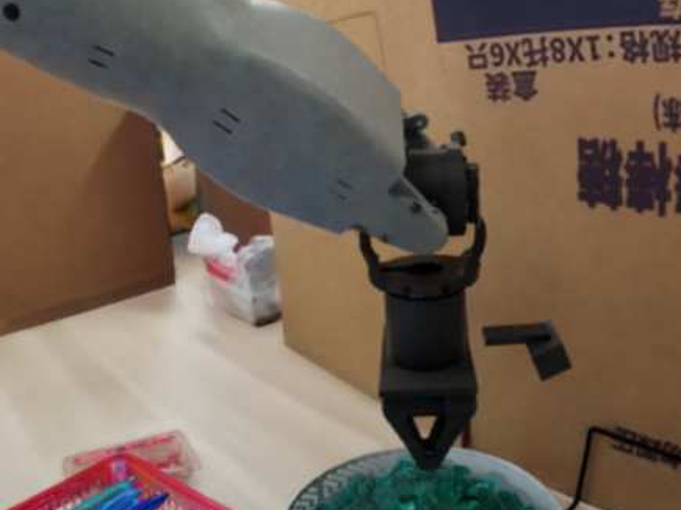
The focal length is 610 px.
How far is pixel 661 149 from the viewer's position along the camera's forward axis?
394mm

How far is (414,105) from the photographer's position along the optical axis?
564 mm

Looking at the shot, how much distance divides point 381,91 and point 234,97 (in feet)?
0.321

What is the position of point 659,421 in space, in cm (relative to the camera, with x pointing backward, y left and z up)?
(-45.3, -27.1, -14.3)

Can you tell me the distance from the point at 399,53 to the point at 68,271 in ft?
2.721

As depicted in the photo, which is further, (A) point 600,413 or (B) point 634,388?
(A) point 600,413

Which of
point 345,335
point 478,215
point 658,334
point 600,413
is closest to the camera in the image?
point 478,215

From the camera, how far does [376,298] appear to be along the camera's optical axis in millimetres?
711

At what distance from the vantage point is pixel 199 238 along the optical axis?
110.0 centimetres

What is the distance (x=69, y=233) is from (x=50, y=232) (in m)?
0.039

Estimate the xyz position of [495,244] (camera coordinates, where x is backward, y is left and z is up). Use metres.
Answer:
(-0.537, -0.140, 0.008)

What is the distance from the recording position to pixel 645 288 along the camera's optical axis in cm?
43.6

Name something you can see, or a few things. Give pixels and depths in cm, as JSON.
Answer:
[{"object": "dark green cubes", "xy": [420, 506], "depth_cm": 46.6}]

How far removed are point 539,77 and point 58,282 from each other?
969mm

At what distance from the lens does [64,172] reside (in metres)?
1.059

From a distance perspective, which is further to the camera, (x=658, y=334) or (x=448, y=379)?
(x=658, y=334)

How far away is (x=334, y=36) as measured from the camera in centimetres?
35.0

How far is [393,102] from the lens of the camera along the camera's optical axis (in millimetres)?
364
